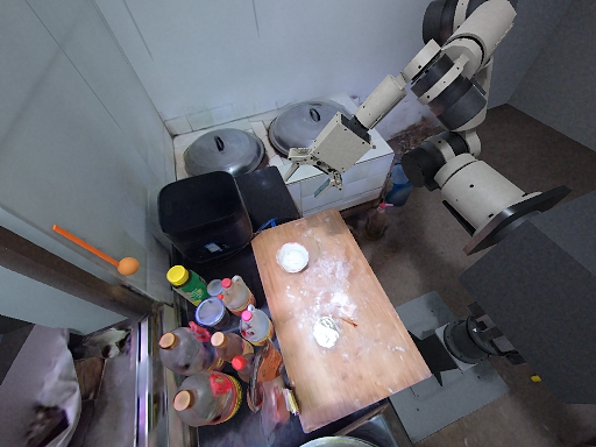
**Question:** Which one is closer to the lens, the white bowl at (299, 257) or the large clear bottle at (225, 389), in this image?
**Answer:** large clear bottle

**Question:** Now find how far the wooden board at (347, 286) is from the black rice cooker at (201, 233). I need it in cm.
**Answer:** 53.6

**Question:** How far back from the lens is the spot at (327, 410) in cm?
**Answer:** 66.2

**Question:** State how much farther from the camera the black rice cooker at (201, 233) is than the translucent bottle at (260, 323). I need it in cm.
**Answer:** 14.5

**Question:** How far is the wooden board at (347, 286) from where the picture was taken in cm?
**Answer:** 85.7

